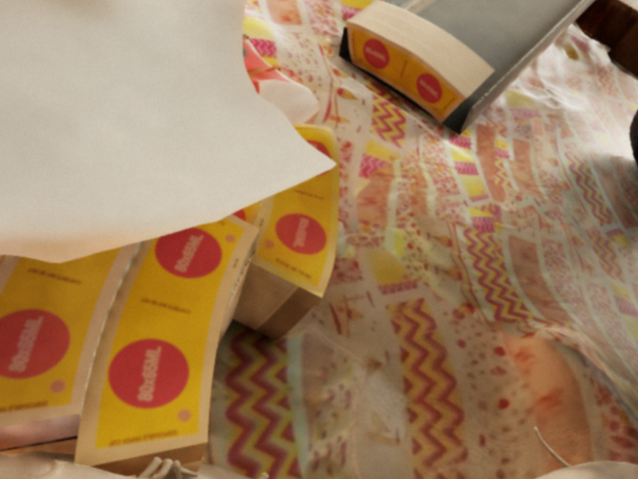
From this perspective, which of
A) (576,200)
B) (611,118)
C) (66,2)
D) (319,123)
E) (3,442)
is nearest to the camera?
(3,442)

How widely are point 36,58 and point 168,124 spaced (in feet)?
0.284

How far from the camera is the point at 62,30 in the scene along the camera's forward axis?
0.350 m

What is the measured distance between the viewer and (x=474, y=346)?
521 millimetres

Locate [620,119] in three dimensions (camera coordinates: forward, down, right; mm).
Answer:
(845, -171, 431)

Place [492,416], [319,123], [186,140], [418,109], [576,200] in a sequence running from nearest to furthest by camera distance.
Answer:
[186,140] → [492,416] → [319,123] → [576,200] → [418,109]

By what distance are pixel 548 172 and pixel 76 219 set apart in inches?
23.42

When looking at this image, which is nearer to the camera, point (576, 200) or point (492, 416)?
point (492, 416)

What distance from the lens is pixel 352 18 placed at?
0.726 m

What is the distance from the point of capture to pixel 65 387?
277 millimetres

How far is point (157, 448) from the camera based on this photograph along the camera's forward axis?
27.5 cm

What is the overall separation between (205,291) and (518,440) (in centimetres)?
27.6

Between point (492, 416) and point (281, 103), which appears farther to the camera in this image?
point (281, 103)

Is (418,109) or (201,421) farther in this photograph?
(418,109)

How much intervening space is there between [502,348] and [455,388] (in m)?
0.065

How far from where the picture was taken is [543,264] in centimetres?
60.7

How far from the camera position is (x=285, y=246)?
406 millimetres

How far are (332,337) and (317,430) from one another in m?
0.085

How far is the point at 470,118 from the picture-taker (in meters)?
0.706

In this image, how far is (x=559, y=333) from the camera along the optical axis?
19.95 inches

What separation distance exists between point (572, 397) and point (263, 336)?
0.243 m

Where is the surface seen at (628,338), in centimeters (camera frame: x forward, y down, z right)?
(56.9, 9.5, 29.8)

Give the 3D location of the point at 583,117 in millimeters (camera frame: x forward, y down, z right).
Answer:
(803, -166, 358)
